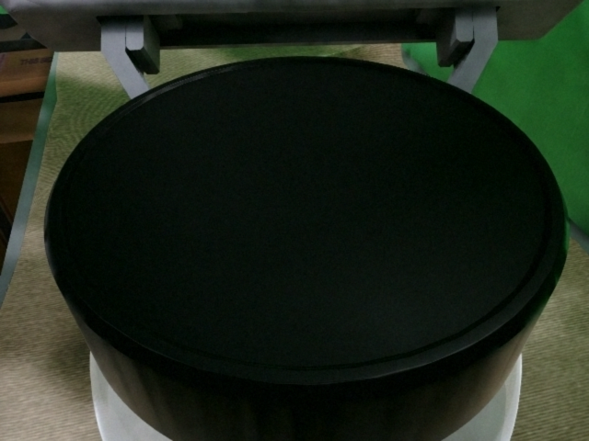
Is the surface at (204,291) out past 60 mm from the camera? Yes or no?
Yes.

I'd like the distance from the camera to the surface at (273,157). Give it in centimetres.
10.1 cm.

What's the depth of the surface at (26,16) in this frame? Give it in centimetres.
15.8 cm.

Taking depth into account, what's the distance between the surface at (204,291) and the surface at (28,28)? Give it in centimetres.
14.0 cm.

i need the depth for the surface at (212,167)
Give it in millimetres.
99 mm.

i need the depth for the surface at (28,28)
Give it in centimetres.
16.6 cm.

